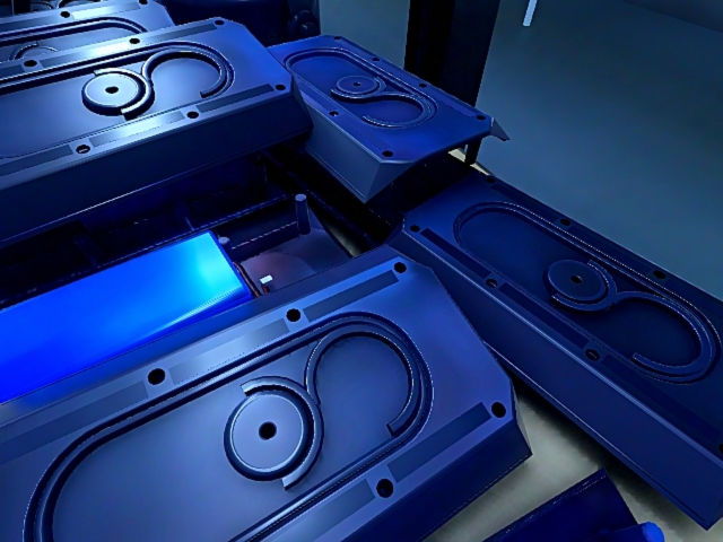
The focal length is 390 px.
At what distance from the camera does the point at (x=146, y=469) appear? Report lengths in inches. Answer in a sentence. Relative to the camera, the point at (x=146, y=469) sits at a depth of 4.8 in.
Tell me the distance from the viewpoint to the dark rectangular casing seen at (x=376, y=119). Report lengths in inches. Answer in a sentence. The dark rectangular casing seen at (x=376, y=119) sits 8.9 in from the camera.
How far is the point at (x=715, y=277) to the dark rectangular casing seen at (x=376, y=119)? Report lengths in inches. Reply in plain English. Straight-line distance, the point at (x=715, y=277) to the dark rectangular casing seen at (x=376, y=119): 59.4 in.
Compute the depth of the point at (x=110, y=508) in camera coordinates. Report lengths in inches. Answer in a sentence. The point at (x=110, y=508) lies at roughly 4.5 in from the camera.
